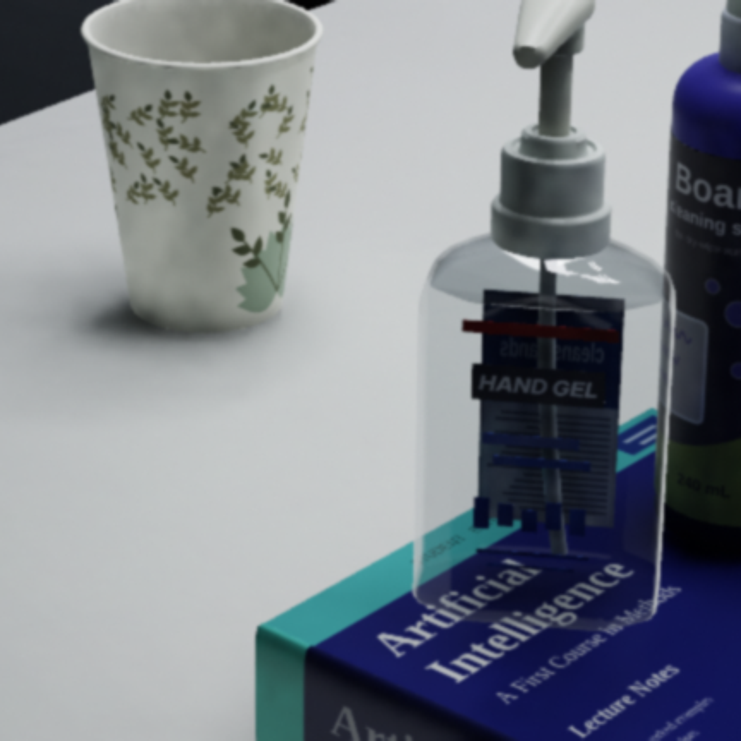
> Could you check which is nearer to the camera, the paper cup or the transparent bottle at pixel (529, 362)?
the transparent bottle
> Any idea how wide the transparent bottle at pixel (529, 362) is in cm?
~7cm
